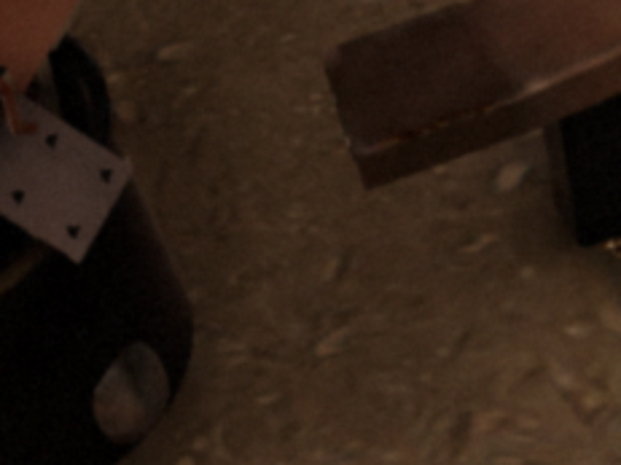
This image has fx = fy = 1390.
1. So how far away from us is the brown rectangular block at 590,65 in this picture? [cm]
About 40.0 cm.
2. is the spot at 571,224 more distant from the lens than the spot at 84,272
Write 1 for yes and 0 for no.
1
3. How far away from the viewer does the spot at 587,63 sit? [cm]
39.9 cm from the camera.
